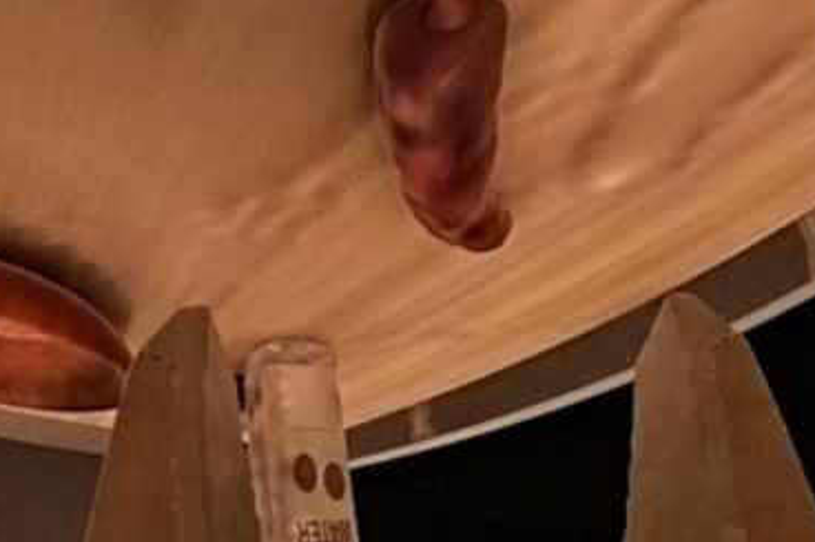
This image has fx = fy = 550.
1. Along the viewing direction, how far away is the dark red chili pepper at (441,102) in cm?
13.9 centimetres
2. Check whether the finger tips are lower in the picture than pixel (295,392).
no
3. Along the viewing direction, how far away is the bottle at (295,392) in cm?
34.3 centimetres
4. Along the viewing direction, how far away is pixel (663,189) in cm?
26.8 centimetres
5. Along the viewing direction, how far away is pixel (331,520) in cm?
30.2 centimetres
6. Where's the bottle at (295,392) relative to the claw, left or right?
left
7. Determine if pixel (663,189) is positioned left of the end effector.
no
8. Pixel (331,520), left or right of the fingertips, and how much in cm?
left by 5.8 centimetres
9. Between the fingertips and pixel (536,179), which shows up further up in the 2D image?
pixel (536,179)
